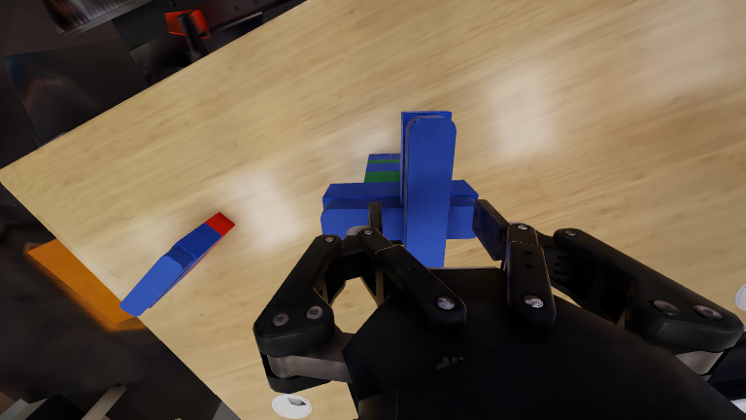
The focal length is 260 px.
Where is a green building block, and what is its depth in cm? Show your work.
Position in the image: (377, 176)
Edge pixels: (364, 177), (395, 176)
Size in the image = √((395 − 364)² + (177 − 176)²) = 31 px
Actual size ≈ 3.1 cm
Depth = focal length × actual size ÷ size in the image = 260 × 3.1 ÷ 31 = 26.0 cm
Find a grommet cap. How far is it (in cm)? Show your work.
Position in the image: (280, 403)
Edge pixels: (273, 407), (310, 407)
Size in the image = 310 − 273 = 37 px
Actual size ≈ 8.8 cm
Depth = focal length × actual size ÷ size in the image = 260 × 8.8 ÷ 37 = 61.8 cm
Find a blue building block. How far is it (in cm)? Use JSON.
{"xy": [434, 159], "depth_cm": 15.9}
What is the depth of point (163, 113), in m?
0.352
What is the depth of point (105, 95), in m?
1.076
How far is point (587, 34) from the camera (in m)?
0.305
